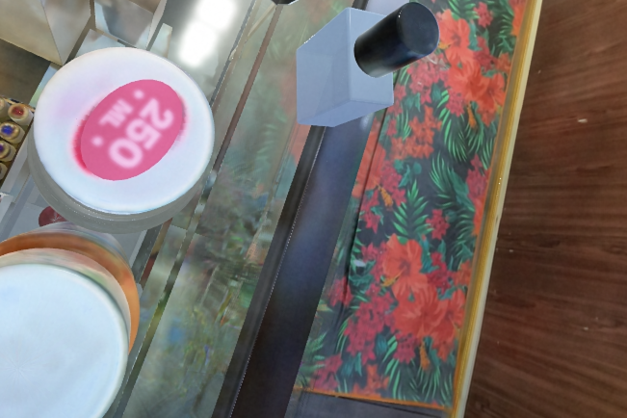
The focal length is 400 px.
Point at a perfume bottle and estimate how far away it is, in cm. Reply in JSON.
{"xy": [358, 93], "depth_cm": 19.5}
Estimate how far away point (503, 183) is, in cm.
163.8
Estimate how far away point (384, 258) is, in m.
1.411
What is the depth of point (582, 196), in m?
1.364
